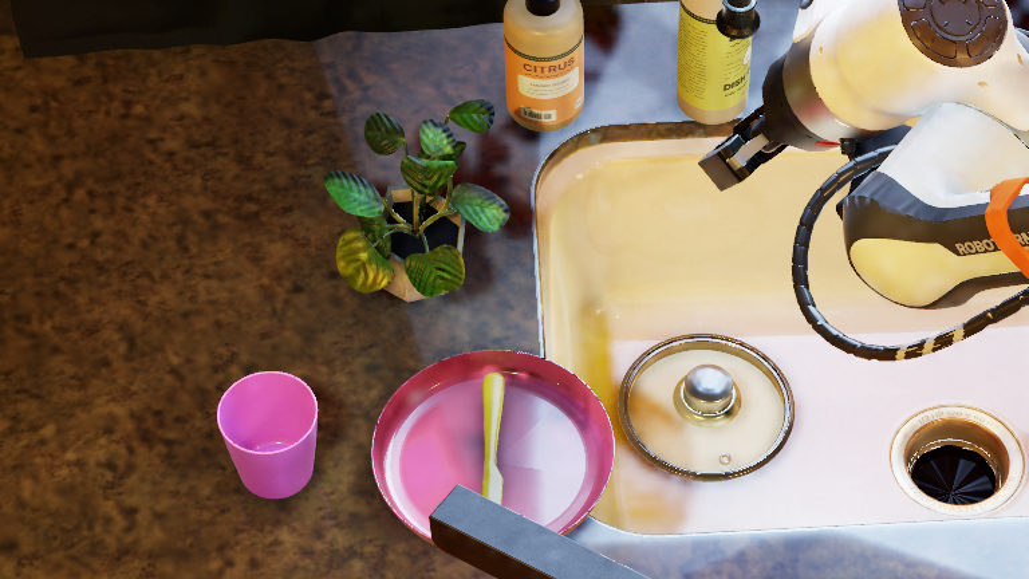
What is the width of the glass pot lid in m?
Roughly 0.15 m.
At what distance from the camera does the orange hand soap bottle located at 537,85 appear in m?
Roughly 2.33 m.
